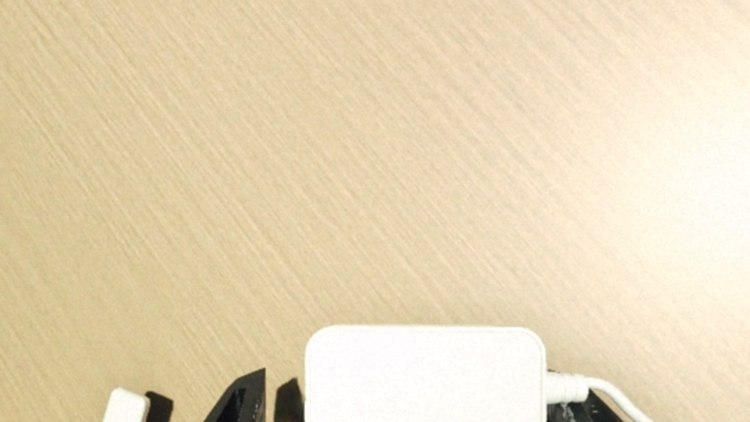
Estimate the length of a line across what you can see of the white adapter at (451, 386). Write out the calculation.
Physical size ≈ 6.7 cm
Edge pixels: (304, 386), (588, 386)
Size in pixels = 588 − 304 = 284 px
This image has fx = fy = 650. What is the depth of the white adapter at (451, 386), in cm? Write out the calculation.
Distance = focal length × physical size / size in pixels = 650 × 6.7 / 284 = 15.3 cm
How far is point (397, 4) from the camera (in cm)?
20.4
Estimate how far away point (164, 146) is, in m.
0.235
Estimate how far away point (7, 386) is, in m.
0.262
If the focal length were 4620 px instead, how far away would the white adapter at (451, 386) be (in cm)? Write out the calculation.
Distance = focal length × physical size / size in pixels = 4620 × 6.7 / 284 = 109.0 cm
